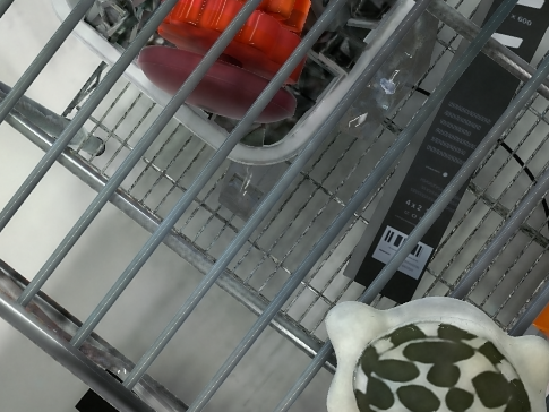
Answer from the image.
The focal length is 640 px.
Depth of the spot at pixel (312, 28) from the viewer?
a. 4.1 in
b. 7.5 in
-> b. 7.5 in
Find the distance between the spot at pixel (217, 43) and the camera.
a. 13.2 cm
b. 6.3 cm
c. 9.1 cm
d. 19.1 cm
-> d. 19.1 cm
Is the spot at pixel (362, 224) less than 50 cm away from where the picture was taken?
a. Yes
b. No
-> b. No
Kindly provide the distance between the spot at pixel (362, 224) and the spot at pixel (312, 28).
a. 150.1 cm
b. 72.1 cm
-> b. 72.1 cm
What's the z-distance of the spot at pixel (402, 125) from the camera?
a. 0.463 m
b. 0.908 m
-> b. 0.908 m
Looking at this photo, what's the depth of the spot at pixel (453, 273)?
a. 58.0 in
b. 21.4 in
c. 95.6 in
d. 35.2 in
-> d. 35.2 in
